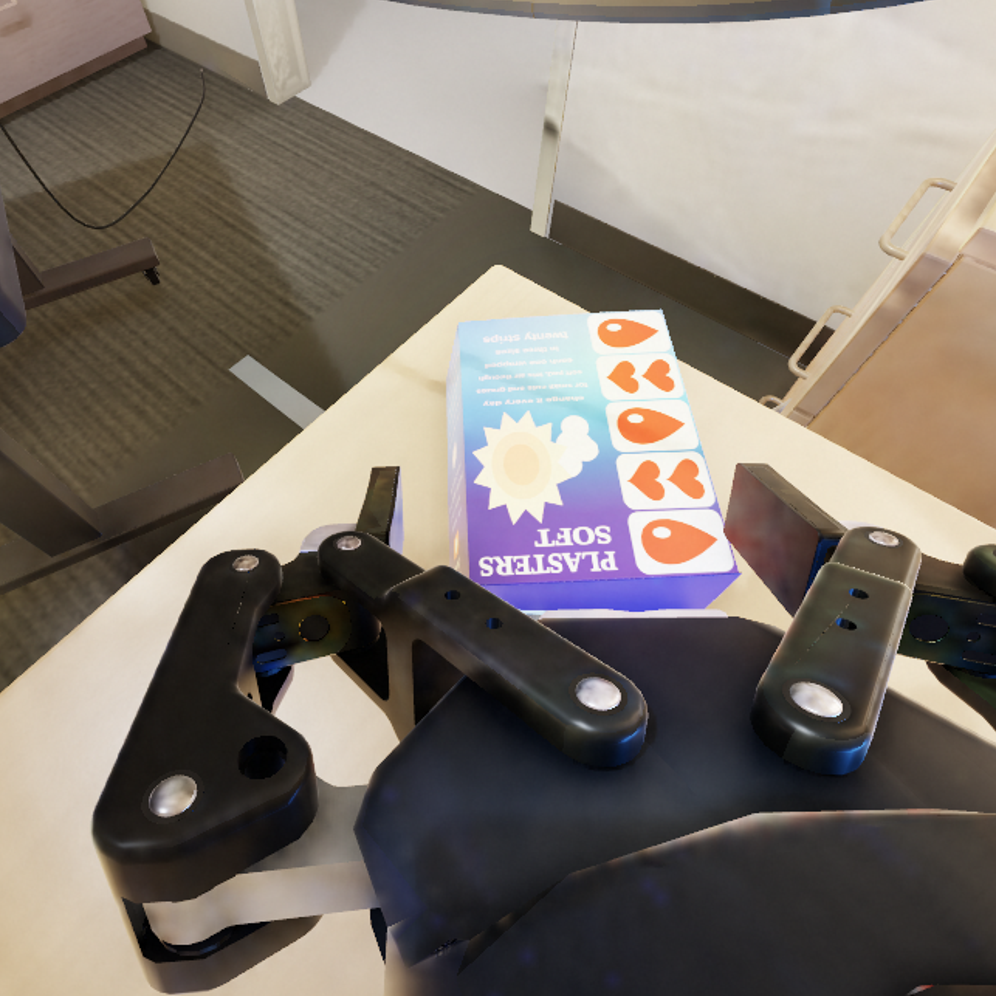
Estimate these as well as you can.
Which way should you move, and how far in each direction, so you point directly at pixel (x=673, y=440)?
Answer:
Roughly 41 millimetres right and 3 millimetres up.
Which way should you move, and how far in each direction, so you point directly at pixel (x=10, y=296)?
Answer:
Roughly 202 millimetres left and 38 millimetres up.
Distance the end effector must still advance to draw even with pixel (x=10, y=296)?
Answer:
Close to 82 millimetres.
